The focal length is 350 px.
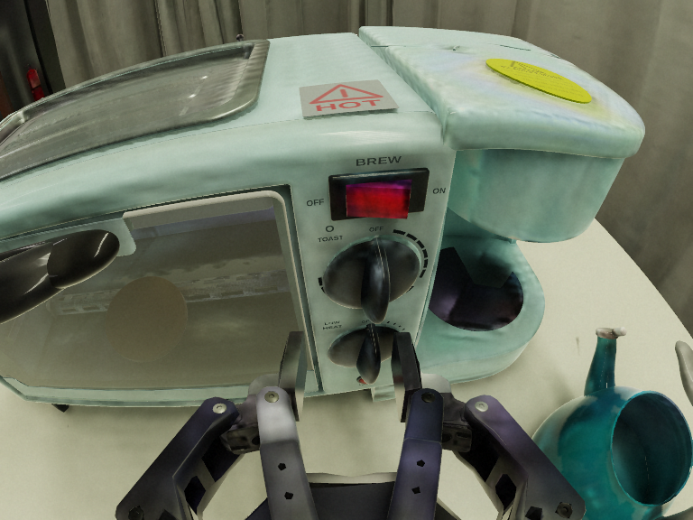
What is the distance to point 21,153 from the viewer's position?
0.14 metres

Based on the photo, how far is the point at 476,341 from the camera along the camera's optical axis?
22.8cm

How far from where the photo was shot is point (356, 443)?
0.22 meters

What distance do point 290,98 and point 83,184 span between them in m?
0.08

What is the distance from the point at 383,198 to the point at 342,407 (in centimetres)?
18.5

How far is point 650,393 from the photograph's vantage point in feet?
0.50

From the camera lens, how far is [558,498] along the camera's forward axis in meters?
0.07

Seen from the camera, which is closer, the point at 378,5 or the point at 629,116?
the point at 629,116

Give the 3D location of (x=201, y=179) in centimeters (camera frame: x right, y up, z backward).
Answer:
(-4.3, 2.4, -9.7)

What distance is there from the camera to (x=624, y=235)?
1.656 feet

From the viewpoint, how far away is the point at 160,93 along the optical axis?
0.16m

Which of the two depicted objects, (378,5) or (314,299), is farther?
(378,5)

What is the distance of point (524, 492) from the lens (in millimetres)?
77

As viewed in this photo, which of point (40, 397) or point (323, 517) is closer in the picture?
point (323, 517)

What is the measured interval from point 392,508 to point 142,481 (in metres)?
0.07

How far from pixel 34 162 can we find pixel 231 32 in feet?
5.19

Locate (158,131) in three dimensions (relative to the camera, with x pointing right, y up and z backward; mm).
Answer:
(-64, 44, -104)

